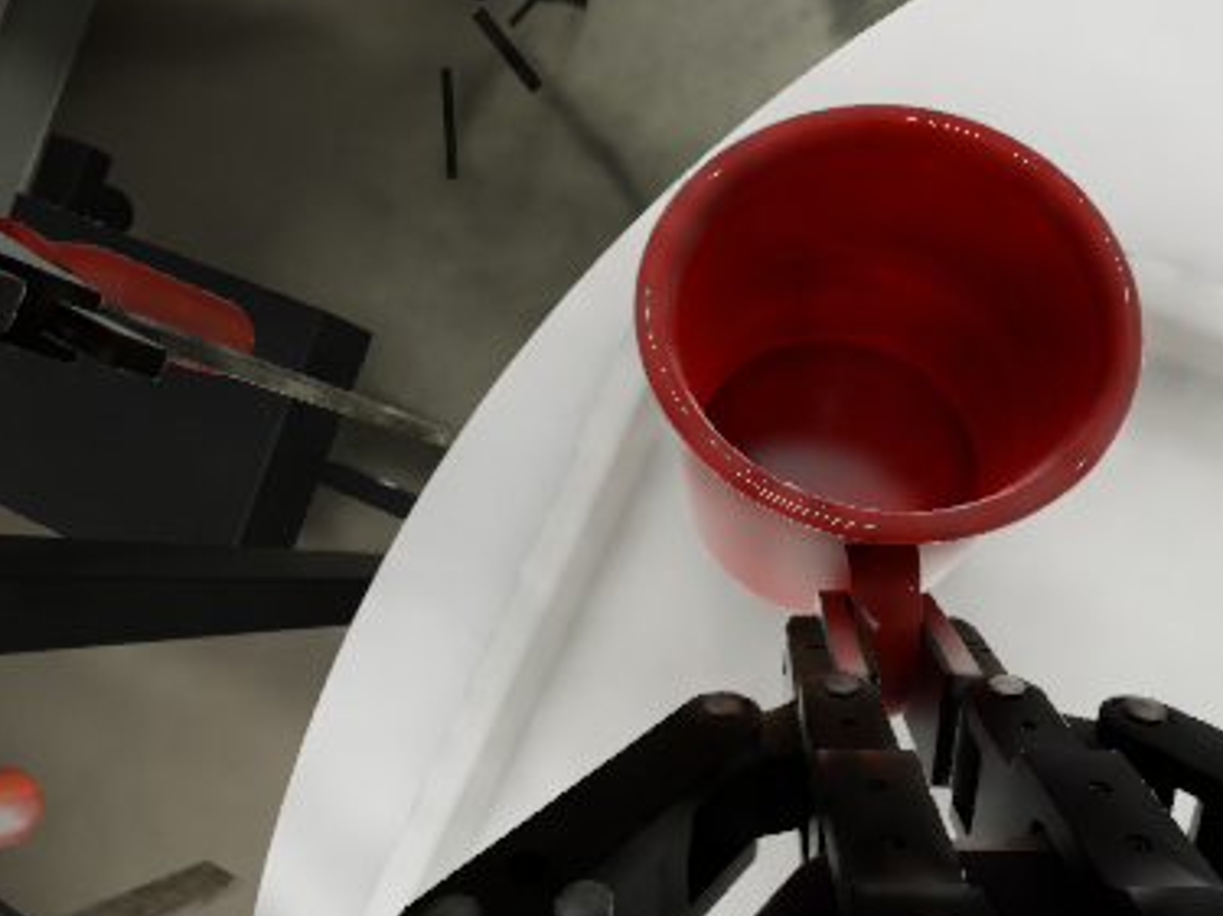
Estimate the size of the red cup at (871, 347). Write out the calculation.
Real size ≈ 10.5 cm
Endpoints: (711, 551), (1029, 147)
Size in pixels = sqrt((1029 - 711)^2 + (551 - 147)^2) = 514 px
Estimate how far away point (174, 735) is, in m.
1.149
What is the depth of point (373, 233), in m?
1.119
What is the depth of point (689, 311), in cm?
17.4
